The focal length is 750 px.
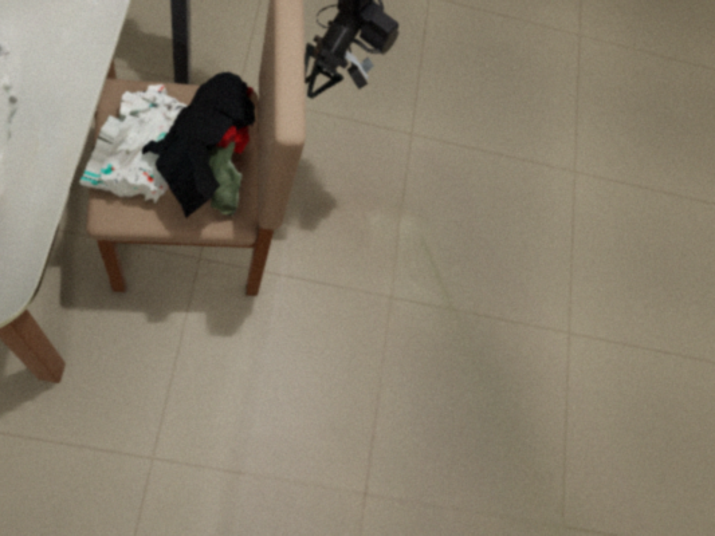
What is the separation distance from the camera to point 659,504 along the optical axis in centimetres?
230.0

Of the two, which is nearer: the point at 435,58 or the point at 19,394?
the point at 19,394

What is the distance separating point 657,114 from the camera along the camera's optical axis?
2822 mm

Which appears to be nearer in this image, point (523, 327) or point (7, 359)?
point (7, 359)

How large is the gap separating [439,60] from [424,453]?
4.541ft

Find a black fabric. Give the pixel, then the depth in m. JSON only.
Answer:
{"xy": [216, 98], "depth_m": 1.777}

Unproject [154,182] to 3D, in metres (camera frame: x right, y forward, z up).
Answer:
(-0.460, 1.705, 0.193)

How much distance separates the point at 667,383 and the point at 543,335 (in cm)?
43.6

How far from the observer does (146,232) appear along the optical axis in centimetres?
177.2

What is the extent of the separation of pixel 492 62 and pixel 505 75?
2.65 inches

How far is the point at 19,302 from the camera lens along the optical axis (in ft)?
4.44

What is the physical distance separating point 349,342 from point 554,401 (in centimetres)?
66.8

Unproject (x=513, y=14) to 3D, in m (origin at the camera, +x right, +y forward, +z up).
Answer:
(0.587, 2.849, 0.960)

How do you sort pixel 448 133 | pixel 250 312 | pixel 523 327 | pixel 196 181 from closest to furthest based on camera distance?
pixel 196 181, pixel 250 312, pixel 523 327, pixel 448 133

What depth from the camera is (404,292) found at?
2370 mm

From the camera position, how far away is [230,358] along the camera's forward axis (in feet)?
7.18

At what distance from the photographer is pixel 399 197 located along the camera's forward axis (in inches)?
97.74

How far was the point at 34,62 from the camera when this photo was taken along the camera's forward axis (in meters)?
1.52
